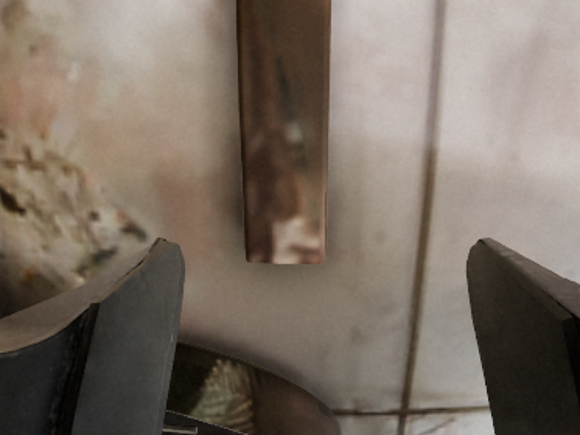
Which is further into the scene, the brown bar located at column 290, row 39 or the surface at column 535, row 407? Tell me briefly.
I'd go with the brown bar located at column 290, row 39.

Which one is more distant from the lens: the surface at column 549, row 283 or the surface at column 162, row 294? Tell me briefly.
The surface at column 162, row 294, I'd say.

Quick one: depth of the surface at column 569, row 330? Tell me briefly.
Roughly 86mm from the viewpoint.

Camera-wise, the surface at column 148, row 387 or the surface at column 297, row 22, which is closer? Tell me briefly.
The surface at column 148, row 387 is the nearer one.

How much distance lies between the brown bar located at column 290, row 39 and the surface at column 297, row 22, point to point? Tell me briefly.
Straight line: 7mm.

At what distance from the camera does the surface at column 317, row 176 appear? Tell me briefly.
The depth is 251mm.

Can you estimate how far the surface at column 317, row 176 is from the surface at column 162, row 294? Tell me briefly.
Around 129mm, point to point.

